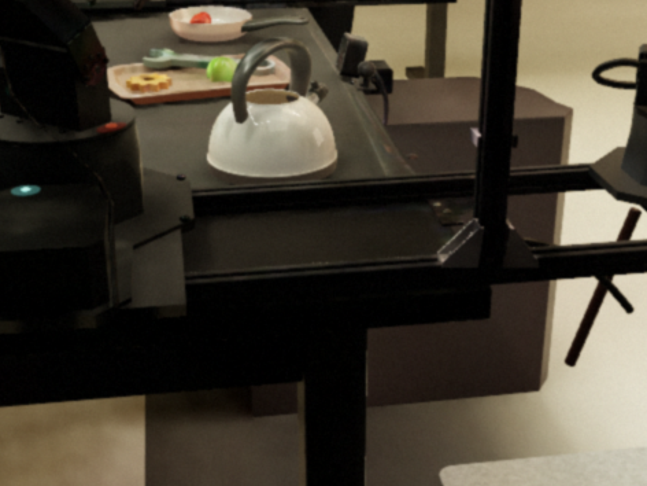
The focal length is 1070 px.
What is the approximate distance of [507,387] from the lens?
81.19 inches

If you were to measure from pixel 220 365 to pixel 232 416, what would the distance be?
1208 millimetres

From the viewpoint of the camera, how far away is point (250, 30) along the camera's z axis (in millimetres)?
1492

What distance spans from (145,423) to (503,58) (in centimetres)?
141.5

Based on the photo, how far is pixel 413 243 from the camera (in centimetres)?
86.5

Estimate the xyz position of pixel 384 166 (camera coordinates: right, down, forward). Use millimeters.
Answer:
(59, -73, 1032)

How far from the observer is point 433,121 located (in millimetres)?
1825

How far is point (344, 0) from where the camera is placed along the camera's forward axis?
172.6 cm

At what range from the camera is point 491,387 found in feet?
6.75

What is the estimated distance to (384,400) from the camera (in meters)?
2.03

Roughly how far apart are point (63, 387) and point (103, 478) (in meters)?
1.08

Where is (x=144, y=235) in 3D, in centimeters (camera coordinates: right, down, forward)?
(-13.5, -0.5, 80.7)

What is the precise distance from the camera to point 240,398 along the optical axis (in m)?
2.06

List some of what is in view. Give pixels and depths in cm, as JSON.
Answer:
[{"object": "white kettle", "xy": [262, 148], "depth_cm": 96.5}, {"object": "frying pan", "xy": [241, 19], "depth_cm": 155.7}]
